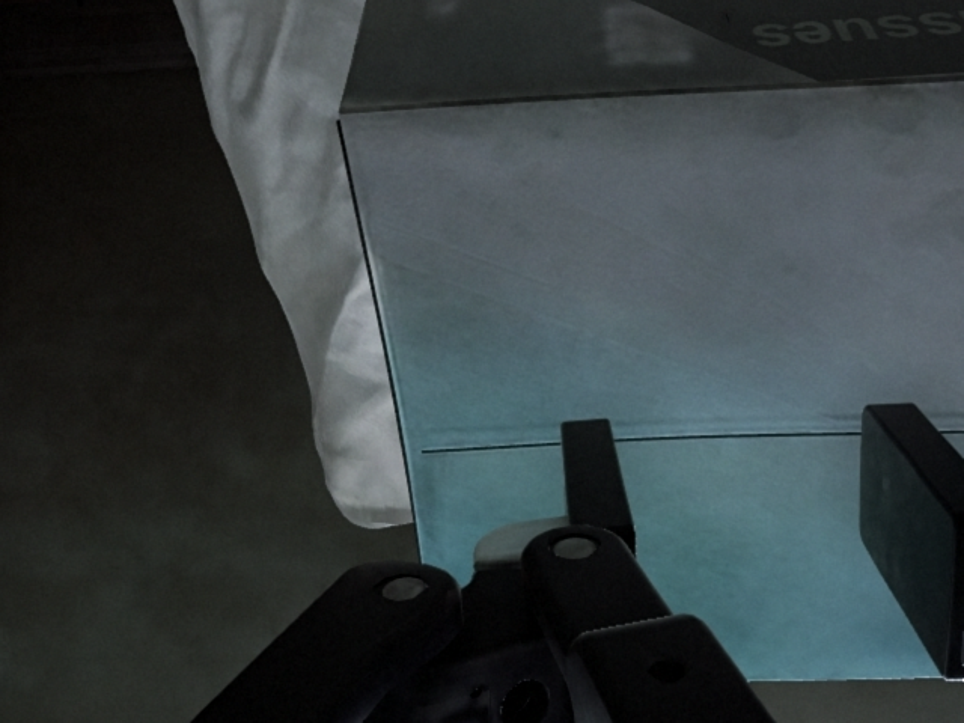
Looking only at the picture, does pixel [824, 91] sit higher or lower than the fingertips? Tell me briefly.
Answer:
In the picture, pixel [824, 91] appears higher than the fingertips.
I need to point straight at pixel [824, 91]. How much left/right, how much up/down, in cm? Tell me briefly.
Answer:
Translate 1.0 centimeters to the right and 5.4 centimeters up.
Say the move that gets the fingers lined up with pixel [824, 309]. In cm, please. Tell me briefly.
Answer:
1.6 centimeters to the right and 1.9 centimeters up.
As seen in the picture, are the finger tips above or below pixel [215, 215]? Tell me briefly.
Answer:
In the picture, the finger tips are below pixel [215, 215].
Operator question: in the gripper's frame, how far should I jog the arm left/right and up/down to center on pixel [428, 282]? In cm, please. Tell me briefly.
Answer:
You'd move 4.6 centimeters to the left and 2.4 centimeters up.
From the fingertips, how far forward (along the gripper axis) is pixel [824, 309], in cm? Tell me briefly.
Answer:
Pixel [824, 309]: 1.9 centimeters.
